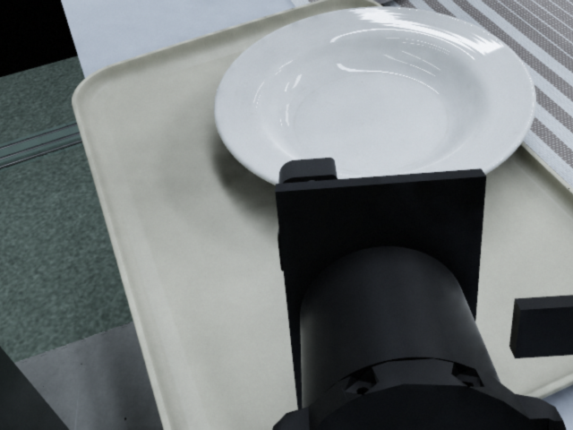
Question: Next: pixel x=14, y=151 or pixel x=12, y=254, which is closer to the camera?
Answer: pixel x=12, y=254

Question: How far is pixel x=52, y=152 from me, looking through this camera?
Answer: 154.1 centimetres

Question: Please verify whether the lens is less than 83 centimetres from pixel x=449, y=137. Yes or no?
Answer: yes

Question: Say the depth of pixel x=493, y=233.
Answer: 37.0 centimetres

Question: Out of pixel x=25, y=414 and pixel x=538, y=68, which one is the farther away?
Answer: pixel x=25, y=414

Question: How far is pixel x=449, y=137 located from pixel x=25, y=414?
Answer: 42.9 centimetres

